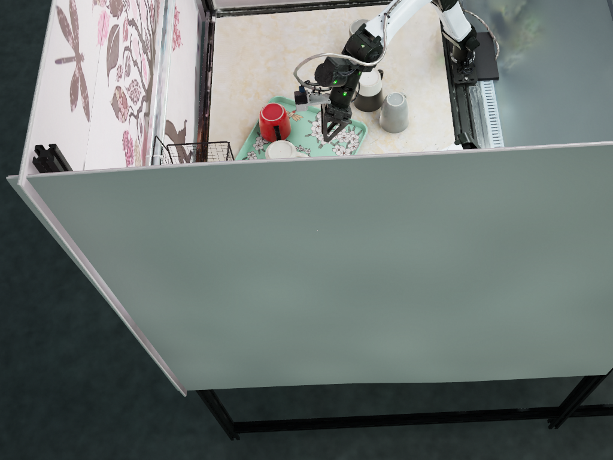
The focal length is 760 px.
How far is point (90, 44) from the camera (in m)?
1.329
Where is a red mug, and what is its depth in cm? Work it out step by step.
Location: (272, 121)
Edges: (259, 125), (289, 118)
Size in the image = √((289 − 259)² + (125 − 118)²) = 31 px
Actual size ≈ 8.6 cm
Depth = focal length × actual size ÷ size in the image = 760 × 8.6 ÷ 31 = 210.8 cm
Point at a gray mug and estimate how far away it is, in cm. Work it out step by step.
Location: (394, 115)
Edges: (393, 92), (395, 133)
Size in the image = √((395 − 393)² + (133 − 92)²) = 41 px
Actual size ≈ 12.0 cm
Depth = focal length × actual size ÷ size in the image = 760 × 12.0 ÷ 41 = 222.4 cm
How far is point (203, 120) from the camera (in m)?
2.241
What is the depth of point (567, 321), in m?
1.551
